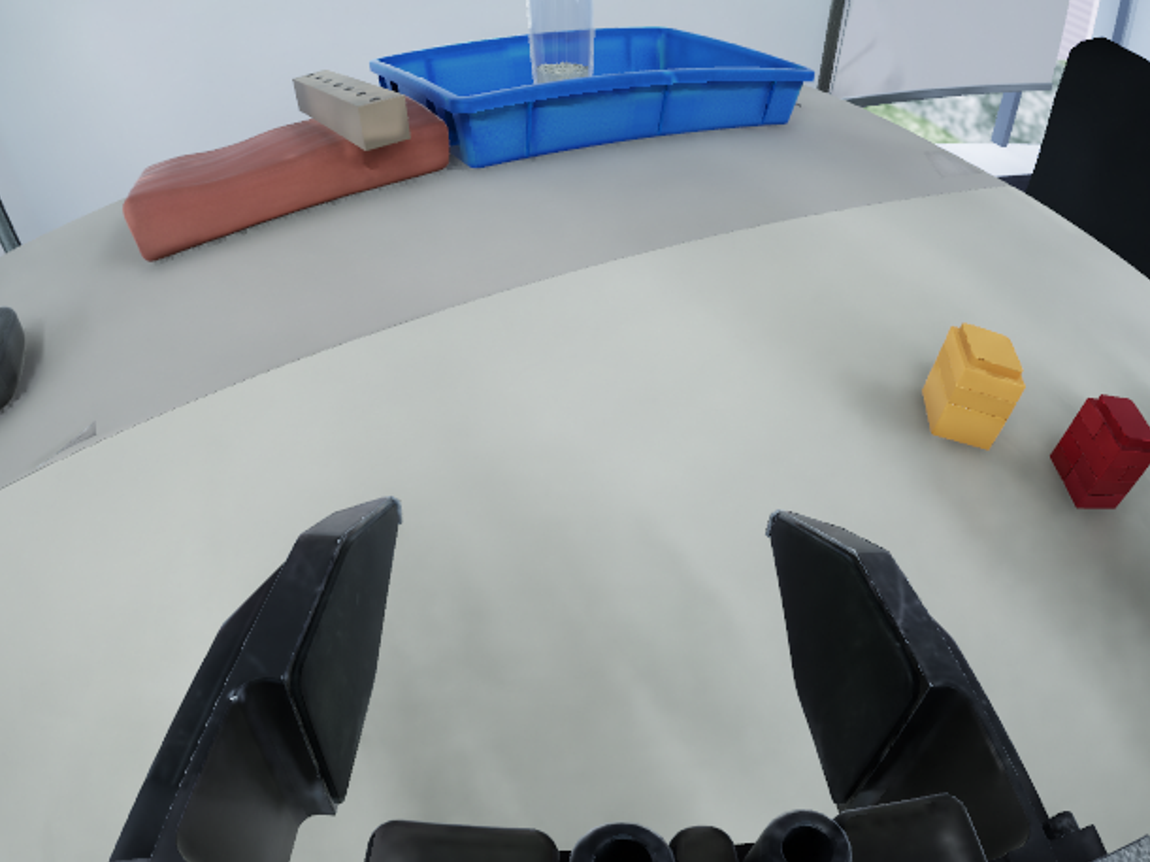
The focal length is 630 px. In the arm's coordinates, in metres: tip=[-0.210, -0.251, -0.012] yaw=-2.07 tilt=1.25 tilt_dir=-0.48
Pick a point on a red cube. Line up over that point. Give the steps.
Red cube: pixel (1088, 472)
Where the gripper would land: (582, 696)
Gap right in the picture ≈ 0.228 m
Gap up in the picture ≈ 0.072 m
Picture right, in the arm's axes = (cos(yaw), sin(yaw)) = (cos(-2.07), sin(-2.07)) = (-0.479, -0.878)
Picture up, in the arm's axes = (-sin(yaw), cos(yaw)) = (0.878, -0.479)
Move = gap right × picture right + gap up × picture up = 0.228 × (-0.479, -0.878) + 0.072 × (0.878, -0.479) = (-0.046, -0.235) m
Goal = tip + move = (-0.210, -0.251) + (-0.046, -0.235) = (-0.256, -0.486) m
Length of the move = √((-0.046)² + (-0.235)²) = 0.239 m
Lined up before the move (within 0.02 m)? 0.239 ≥ 0.02, so no
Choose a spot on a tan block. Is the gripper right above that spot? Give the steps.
Tan block: pixel (323, 102)
Where the gripper would land: (582, 696)
Gap right in the picture ≈ -0.176 m
Gap up in the picture ≈ 0.395 m
Picture right, in the arm's axes = (cos(yaw), sin(yaw)) = (cos(-2.07), sin(-2.07)) = (-0.479, -0.878)
Picture up, in the arm's axes = (-sin(yaw), cos(yaw)) = (0.878, -0.479)
Move = gap right × picture right + gap up × picture up = -0.176 × (-0.479, -0.878) + 0.395 × (0.878, -0.479) = (0.431, -0.035) m
Goal = tip + move = (-0.210, -0.251) + (0.431, -0.035) = (0.221, -0.286) m
Length of the move = √(0.431² + (-0.035)²) = 0.432 m
Lined up (within 0.02 m)? 0.432 ≥ 0.02, so no
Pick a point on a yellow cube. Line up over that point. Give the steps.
Yellow cube: pixel (975, 397)
Where the gripper would land: (582, 696)
Gap right in the picture ≈ 0.169 m
Gap up in the picture ≈ 0.106 m
Picture right, in the arm's axes = (cos(yaw), sin(yaw)) = (cos(-2.07), sin(-2.07)) = (-0.479, -0.878)
Picture up, in the arm's axes = (-sin(yaw), cos(yaw)) = (0.878, -0.479)
Move = gap right × picture right + gap up × picture up = 0.169 × (-0.479, -0.878) + 0.106 × (0.878, -0.479) = (0.012, -0.199) m
Goal = tip + move = (-0.210, -0.251) + (0.012, -0.199) = (-0.198, -0.450) m
Length of the move = √(0.012² + (-0.199)²) = 0.199 m
Lined up before the move (within 0.02 m)? 0.199 ≥ 0.02, so no
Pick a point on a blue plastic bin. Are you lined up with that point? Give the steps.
Blue plastic bin: pixel (491, 114)
Where the gripper would land: (582, 696)
Gap right in the picture ≈ -0.051 m
Gap up in the picture ≈ 0.380 m
Picture right, in the arm's axes = (cos(yaw), sin(yaw)) = (cos(-2.07), sin(-2.07)) = (-0.479, -0.878)
Picture up, in the arm's axes = (-sin(yaw), cos(yaw)) = (0.878, -0.479)
Move = gap right × picture right + gap up × picture up = -0.051 × (-0.479, -0.878) + 0.380 × (0.878, -0.479) = (0.358, -0.137) m
Goal = tip + move = (-0.210, -0.251) + (0.358, -0.137) = (0.148, -0.388) m
Length of the move = √(0.358² + (-0.137)²) = 0.383 m
Lined up (within 0.02 m)? 0.383 ≥ 0.02, so no
